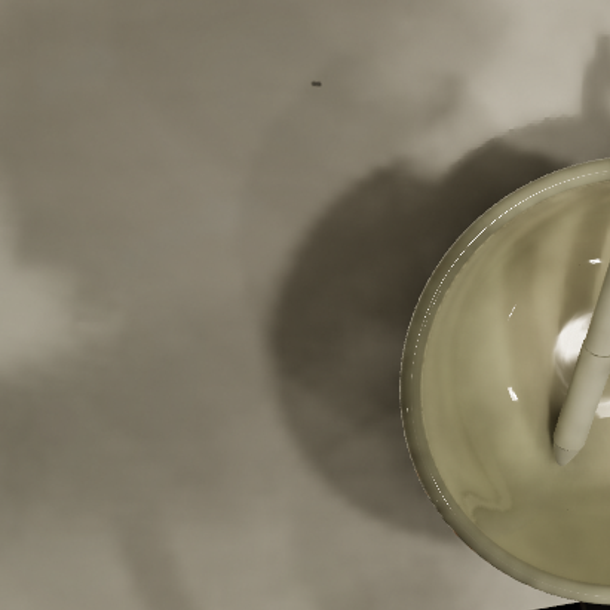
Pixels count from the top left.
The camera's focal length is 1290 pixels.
Q1. Is the spot at pixel x=5, y=248 out past 200 millimetres from the camera?
A1. yes

Q2. The spot at pixel x=601, y=570 is how far from the camera? (Unit: mm) Use a full sentence.
A2. The estimated depth of the spot at pixel x=601, y=570 from the camera is 383 millimetres.

Q3. How far off is the spot at pixel x=224, y=229 from whoever took this picture? (Unit: mm) Use a full sentence.
A3. Along the camera's viewing axis, the spot at pixel x=224, y=229 is 428 millimetres out.

Q4. what is distance of the spot at pixel x=321, y=125 to the camera
(Unit: mm) Use a full sentence.
A4. Measured from the camera, the spot at pixel x=321, y=125 is 420 millimetres away.

Q5. Estimate depth: the spot at pixel x=440, y=40. (Unit: mm) Use a full sentence.
A5. Looking through the camera, the spot at pixel x=440, y=40 is about 414 millimetres away.

Q6. What's the depth to the spot at pixel x=532, y=505? (Unit: mm) Use a full sentence.
A6. In this image, the depth of the spot at pixel x=532, y=505 is roughly 408 millimetres.

